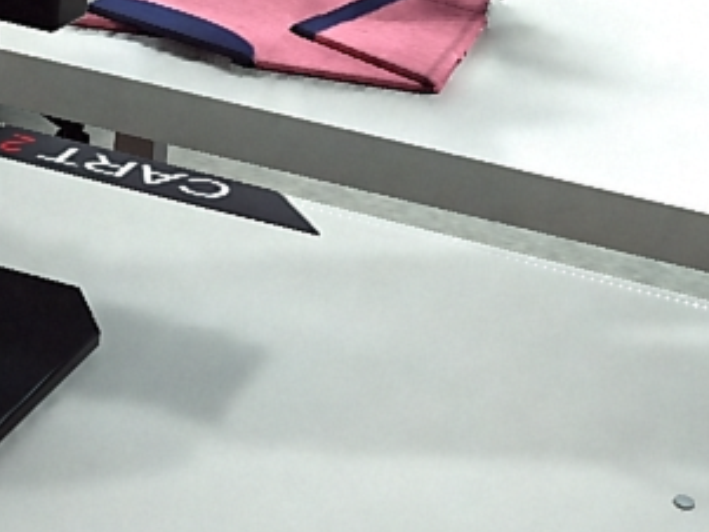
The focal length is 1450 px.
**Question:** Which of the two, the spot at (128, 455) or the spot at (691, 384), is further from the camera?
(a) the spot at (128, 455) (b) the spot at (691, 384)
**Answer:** (b) the spot at (691, 384)

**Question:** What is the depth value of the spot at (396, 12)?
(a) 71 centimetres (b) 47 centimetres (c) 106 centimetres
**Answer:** (a) 71 centimetres

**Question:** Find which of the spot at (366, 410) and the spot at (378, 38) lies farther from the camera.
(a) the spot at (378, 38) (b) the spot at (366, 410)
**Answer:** (a) the spot at (378, 38)

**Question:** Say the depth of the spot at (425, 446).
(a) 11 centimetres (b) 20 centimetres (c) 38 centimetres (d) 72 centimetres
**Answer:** (c) 38 centimetres

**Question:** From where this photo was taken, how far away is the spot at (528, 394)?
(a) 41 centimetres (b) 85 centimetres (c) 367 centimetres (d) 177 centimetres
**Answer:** (a) 41 centimetres

